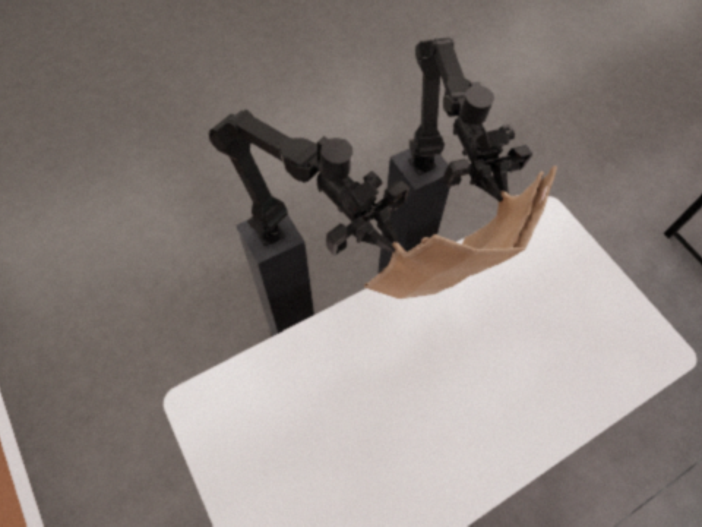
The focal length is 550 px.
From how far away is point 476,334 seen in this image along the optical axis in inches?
54.45

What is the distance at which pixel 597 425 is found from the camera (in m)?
1.274

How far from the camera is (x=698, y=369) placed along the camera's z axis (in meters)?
2.177

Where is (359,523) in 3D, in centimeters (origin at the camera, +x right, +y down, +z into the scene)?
(1.8, 55.2, 117.6)

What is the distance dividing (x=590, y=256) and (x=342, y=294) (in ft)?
3.553

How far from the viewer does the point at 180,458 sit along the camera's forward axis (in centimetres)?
199.7

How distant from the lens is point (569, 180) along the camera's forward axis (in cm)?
262.0

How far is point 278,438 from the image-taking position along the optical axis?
126.1 cm

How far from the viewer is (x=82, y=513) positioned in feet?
6.274

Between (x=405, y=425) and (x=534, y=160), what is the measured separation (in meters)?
1.830

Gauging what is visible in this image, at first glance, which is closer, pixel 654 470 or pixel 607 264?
pixel 607 264

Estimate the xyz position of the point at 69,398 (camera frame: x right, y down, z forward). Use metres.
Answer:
(-1.037, 0.499, 2.095)

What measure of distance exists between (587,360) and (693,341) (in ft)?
4.014

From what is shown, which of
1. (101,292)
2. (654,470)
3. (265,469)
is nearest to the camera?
(265,469)

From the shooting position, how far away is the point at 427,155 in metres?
1.548

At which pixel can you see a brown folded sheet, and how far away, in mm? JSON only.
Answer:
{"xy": [446, 258], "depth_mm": 918}

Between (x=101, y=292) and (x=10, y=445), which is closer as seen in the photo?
(x=10, y=445)

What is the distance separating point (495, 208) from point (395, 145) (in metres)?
0.578
